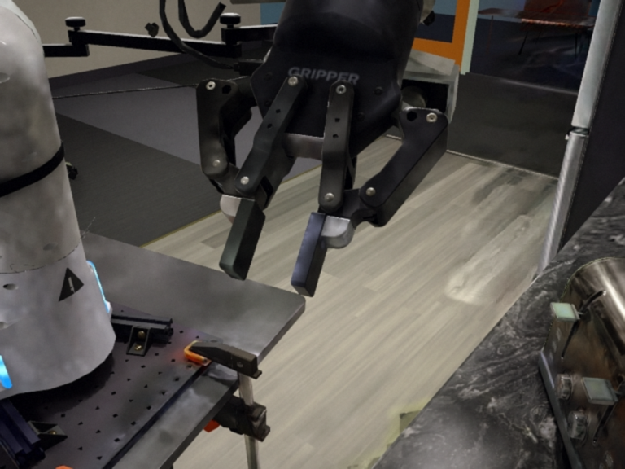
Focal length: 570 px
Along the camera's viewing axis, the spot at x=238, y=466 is 164.3 centimetres out.
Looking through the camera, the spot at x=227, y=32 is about 86.0 centimetres away.
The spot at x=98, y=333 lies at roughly 65.7 centimetres from the camera.
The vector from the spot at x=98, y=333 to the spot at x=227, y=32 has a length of 47.6 centimetres.
